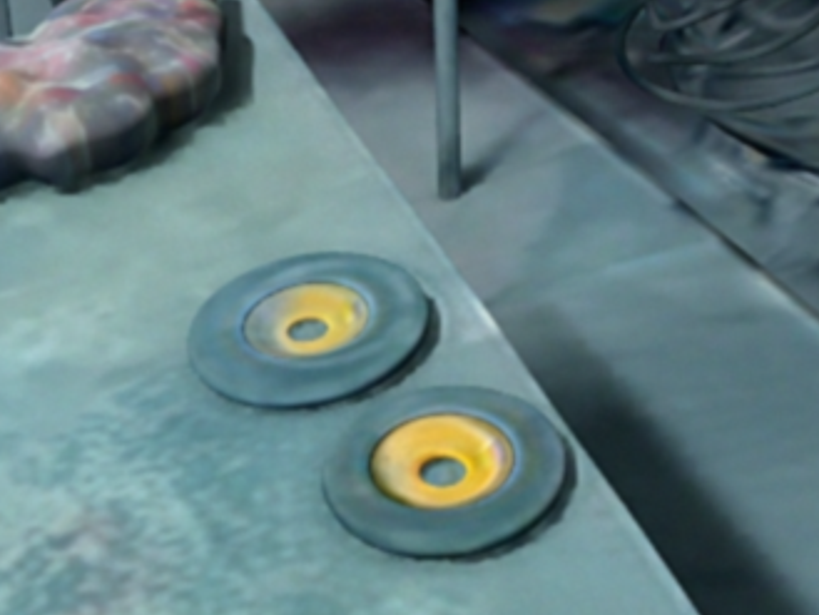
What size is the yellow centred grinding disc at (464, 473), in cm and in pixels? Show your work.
Actual size ≈ 8.3 cm
Opposite edges: (321, 473), (567, 473)
Size in pixels = 567 - 321 = 246 px
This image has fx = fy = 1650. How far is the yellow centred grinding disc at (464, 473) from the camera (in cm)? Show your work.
Depth = focal length * actual size / size in pixels = 1650 * 8.3 / 246 = 55.7 cm
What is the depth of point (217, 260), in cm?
70.6
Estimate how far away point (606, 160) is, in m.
1.397
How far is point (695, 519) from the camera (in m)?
1.018
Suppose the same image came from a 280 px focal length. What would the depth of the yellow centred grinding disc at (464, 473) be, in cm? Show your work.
Depth = focal length * actual size / size in pixels = 280 * 8.3 / 246 = 9.4 cm
